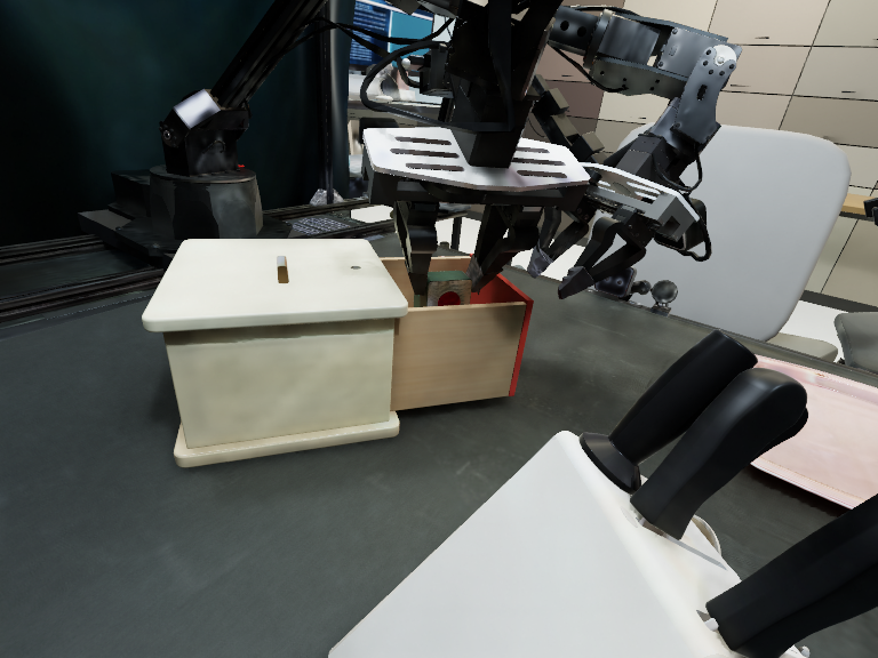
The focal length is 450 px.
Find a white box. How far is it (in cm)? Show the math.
Position in the image: (350, 336)
Opposite edges: (168, 356), (533, 302)
Apparent span = √((533 - 168)² + (356 - 302)²) = 369 px
Physical span ≈ 24.5 cm
Distance from the camera = focal length · physical span / apparent span = 450 · 24.5 / 369 = 29.9 cm
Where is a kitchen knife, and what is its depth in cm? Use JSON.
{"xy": [780, 394], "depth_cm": 11.3}
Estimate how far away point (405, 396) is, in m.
0.344
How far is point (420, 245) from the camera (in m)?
0.293
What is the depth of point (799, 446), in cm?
36.9
